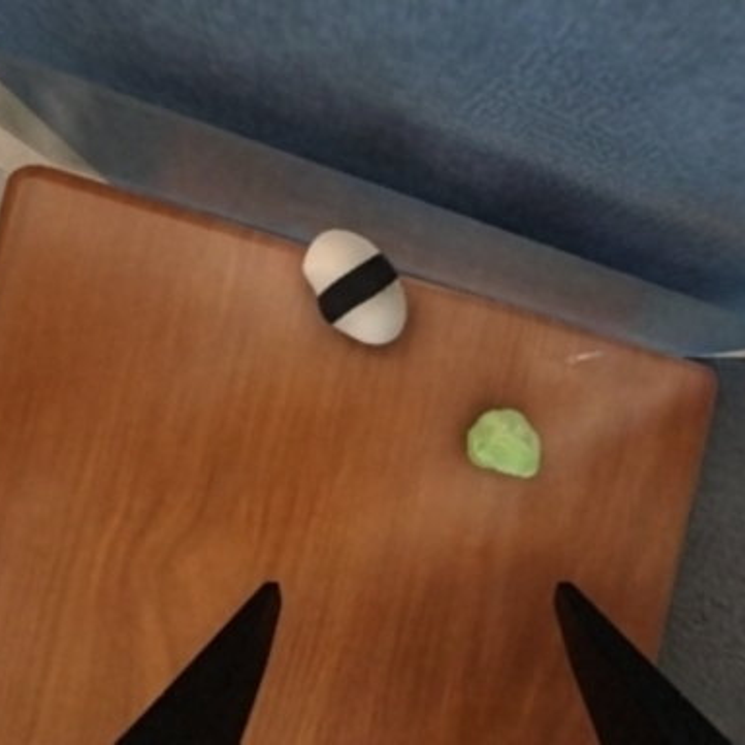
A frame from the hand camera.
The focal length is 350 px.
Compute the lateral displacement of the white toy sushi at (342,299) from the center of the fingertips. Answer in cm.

Left by 3.0 centimetres

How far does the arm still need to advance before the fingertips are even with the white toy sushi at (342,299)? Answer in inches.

~2.5 inches

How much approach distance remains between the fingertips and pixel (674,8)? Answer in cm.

~6.5 centimetres

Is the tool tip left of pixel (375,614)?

No

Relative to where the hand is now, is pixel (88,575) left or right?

Left

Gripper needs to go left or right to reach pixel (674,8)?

Right

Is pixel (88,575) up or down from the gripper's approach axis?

Down

